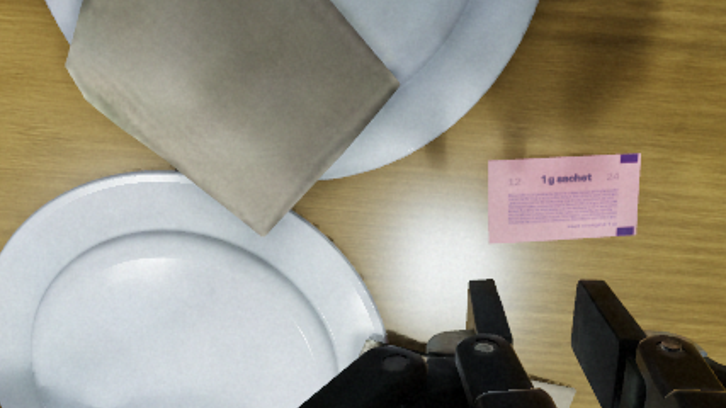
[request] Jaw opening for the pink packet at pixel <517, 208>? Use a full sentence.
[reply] The span of the pink packet at pixel <517, 208> from edge to edge is 3.4cm.
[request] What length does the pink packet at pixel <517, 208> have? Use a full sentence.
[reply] Based on the photo, the length of the pink packet at pixel <517, 208> is estimated at 6.1cm.
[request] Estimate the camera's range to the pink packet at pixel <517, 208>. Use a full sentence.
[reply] The pink packet at pixel <517, 208> has a depth from the camera of 24.5cm.
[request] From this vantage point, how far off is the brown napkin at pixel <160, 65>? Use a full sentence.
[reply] The distance between the lens and the brown napkin at pixel <160, 65> is 21.8cm.
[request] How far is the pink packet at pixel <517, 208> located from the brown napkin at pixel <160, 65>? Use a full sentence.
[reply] The vector from the pink packet at pixel <517, 208> to the brown napkin at pixel <160, 65> has a length of 14.7cm.
